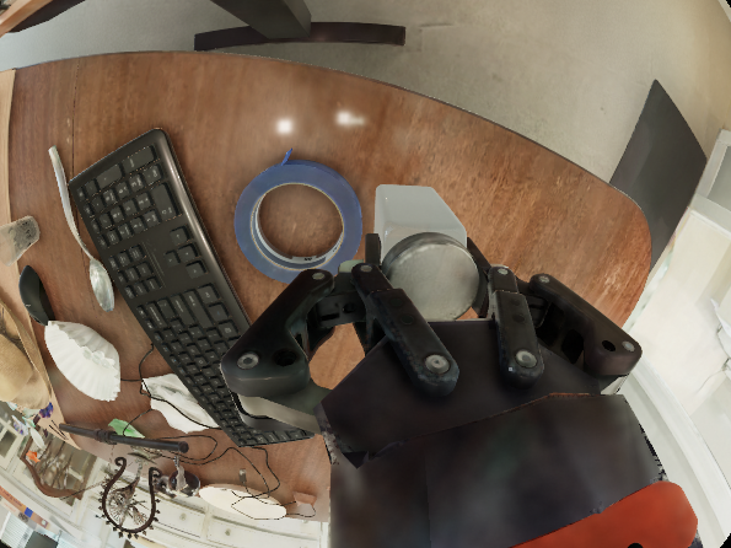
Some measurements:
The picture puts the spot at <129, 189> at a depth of 0.23 m.
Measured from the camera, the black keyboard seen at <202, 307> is 0.30 m away.
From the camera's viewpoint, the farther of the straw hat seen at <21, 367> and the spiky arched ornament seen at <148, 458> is the spiky arched ornament.
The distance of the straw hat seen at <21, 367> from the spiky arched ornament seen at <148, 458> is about 0.33 m.
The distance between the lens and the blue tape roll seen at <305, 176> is 0.23 m.
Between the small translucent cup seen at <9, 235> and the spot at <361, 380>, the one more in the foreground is the spot at <361, 380>.
